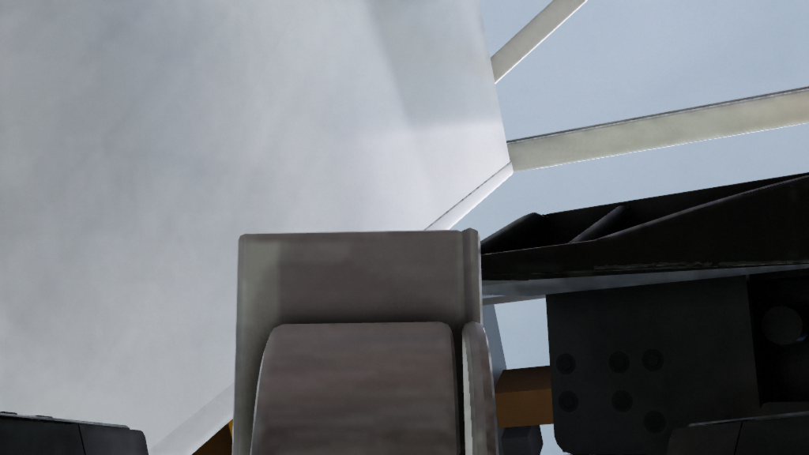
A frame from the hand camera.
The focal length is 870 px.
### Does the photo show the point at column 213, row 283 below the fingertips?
No.

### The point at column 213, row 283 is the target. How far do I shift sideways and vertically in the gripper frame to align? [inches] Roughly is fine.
3 in left, 4 in down.

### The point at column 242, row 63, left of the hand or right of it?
Left.

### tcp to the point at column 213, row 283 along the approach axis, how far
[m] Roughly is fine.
0.20 m.

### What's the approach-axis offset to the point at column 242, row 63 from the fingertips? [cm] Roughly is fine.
28 cm.

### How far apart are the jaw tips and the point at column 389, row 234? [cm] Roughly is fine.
3 cm.

